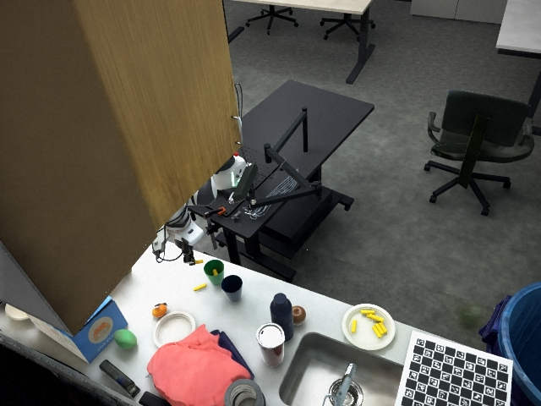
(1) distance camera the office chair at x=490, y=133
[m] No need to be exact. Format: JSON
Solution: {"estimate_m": 2.6}
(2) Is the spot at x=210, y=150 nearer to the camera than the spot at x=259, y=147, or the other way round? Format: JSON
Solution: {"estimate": "spot at x=210, y=150"}
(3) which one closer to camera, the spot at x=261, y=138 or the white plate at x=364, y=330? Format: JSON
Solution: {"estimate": "white plate at x=364, y=330"}
